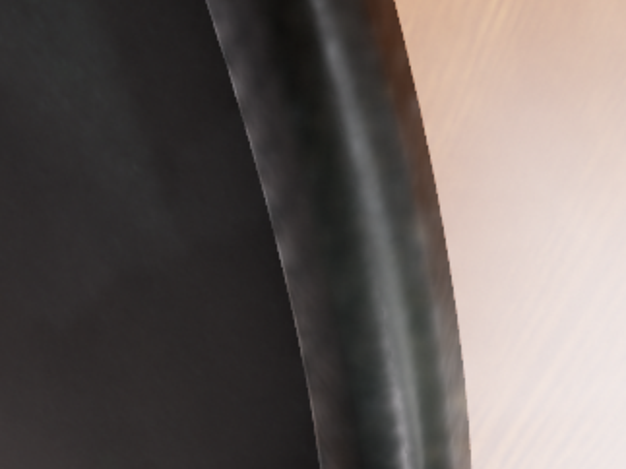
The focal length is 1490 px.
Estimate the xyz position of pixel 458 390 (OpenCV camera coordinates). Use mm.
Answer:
(8, 9, 88)

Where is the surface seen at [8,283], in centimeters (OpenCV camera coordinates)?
(-2.7, 0.4, 13.3)

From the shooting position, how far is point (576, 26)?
0.20m

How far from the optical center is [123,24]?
10.6 centimetres

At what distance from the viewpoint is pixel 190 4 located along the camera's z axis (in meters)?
0.10

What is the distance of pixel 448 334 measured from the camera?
0.09m

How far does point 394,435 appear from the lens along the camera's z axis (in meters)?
0.09

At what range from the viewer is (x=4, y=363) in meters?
0.14

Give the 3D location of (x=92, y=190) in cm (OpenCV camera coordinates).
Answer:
(-1.8, -0.3, 11.9)

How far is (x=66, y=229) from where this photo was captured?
0.12m

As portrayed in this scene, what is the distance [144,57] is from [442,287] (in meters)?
0.04

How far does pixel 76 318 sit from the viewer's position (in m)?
0.13

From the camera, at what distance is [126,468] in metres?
0.14
